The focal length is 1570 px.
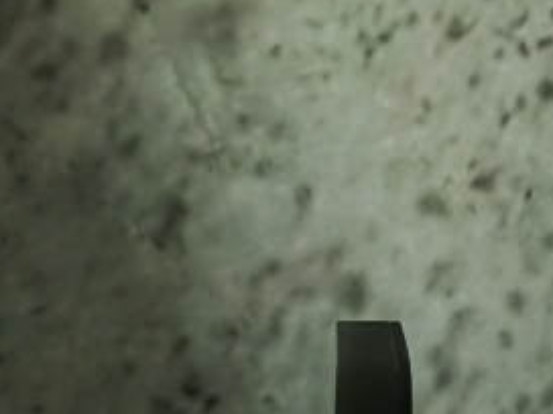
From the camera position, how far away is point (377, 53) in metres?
0.239

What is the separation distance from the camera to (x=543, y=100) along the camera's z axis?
25.5cm

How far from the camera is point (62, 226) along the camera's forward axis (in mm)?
222

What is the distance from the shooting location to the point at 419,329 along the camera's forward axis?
0.253m

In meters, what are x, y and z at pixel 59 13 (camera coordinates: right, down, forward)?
(-0.030, -0.027, 0.215)

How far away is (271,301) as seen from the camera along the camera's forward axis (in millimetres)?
240

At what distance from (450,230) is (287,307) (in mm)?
31

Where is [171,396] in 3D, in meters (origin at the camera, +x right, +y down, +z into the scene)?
(-0.016, 0.028, 0.236)

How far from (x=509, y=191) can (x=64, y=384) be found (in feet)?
0.260

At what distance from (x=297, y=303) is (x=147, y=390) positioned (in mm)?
27

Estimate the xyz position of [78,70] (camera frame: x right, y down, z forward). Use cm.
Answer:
(-2.7, -1.9, 21.8)

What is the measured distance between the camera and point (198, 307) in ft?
0.770

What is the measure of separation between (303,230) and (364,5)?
3.6 centimetres

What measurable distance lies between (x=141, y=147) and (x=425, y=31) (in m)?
0.049

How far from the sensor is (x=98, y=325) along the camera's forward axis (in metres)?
0.228

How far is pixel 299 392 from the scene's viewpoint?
24.6cm

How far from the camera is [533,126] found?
0.837 feet
